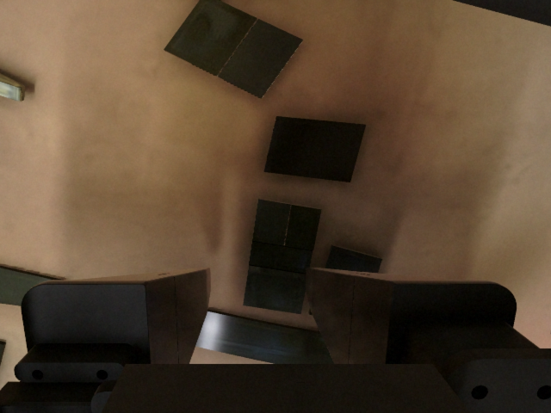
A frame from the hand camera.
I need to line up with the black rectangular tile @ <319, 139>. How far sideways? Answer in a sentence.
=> Seen from the wrist camera, the black rectangular tile @ <319, 139> is offset from the fingertips by 2.7 cm to the right.
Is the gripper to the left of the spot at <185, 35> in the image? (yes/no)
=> no
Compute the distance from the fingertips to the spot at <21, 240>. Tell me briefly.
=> The spot at <21, 240> lies roughly 11.4 cm from the fingertips.
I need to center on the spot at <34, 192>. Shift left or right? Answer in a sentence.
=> Aligning the TCP with the spot at <34, 192> requires a shift to the left.
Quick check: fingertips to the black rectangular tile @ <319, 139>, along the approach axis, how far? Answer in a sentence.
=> Measured along the approach axis, the fingertips are short of the black rectangular tile @ <319, 139> by 1.5 cm.
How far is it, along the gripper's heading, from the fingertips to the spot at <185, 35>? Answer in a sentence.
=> The spot at <185, 35> lies ahead of the gripper tips, along the gripper axis, by 1.6 cm.
